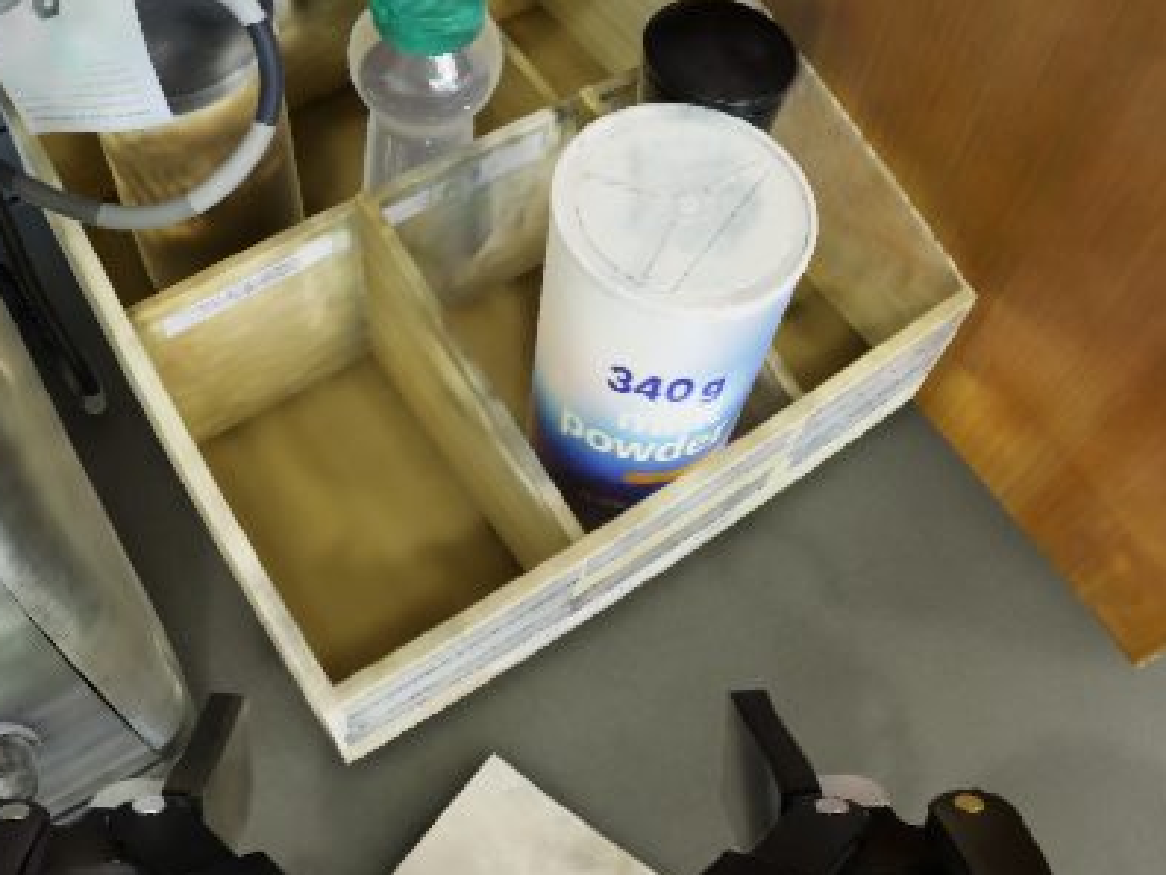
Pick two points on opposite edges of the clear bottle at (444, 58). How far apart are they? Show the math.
Real size ≈ 5.4 cm
Edges: (349, 71), (501, 51)
Size in pixels = √((501 - 349)² + (71 - 51)²) = 153 px
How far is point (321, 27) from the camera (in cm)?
54.4
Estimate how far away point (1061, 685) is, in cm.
42.2
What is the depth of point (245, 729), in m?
0.188
